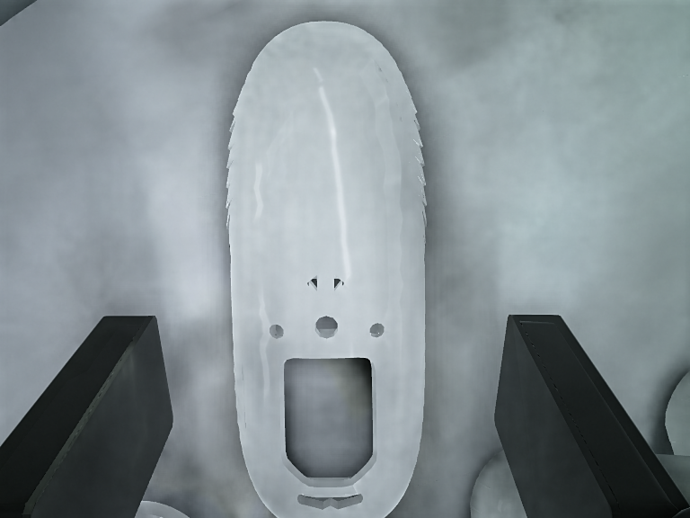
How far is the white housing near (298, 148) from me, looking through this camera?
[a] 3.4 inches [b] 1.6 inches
a

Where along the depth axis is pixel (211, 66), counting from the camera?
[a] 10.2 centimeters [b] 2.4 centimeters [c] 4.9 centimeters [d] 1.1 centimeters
a

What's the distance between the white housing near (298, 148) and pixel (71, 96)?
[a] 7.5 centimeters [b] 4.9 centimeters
b

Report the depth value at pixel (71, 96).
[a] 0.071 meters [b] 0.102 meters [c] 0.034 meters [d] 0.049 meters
b

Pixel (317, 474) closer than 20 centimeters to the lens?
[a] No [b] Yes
b

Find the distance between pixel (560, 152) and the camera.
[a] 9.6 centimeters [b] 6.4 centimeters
a

